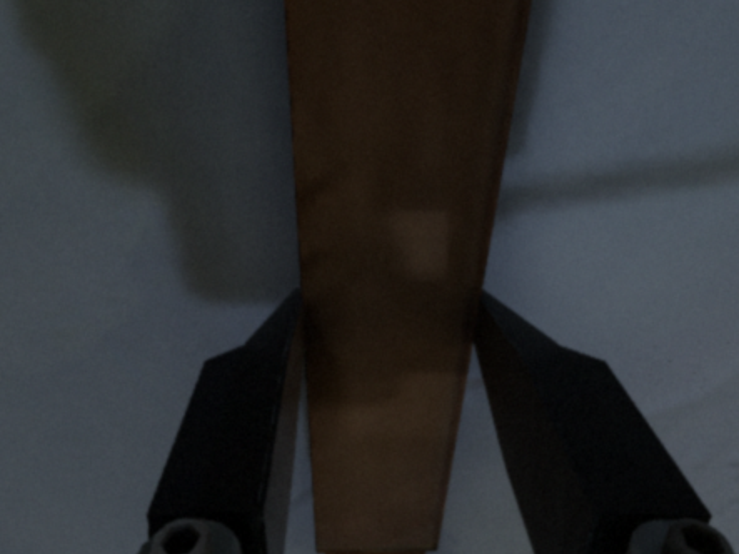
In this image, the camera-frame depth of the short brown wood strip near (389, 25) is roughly 7.6 centimetres.
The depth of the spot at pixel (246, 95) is 10.7 centimetres.
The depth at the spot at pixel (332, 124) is 8.4 centimetres.
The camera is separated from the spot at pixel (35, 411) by 15.8 centimetres.
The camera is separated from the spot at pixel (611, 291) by 13.8 centimetres.
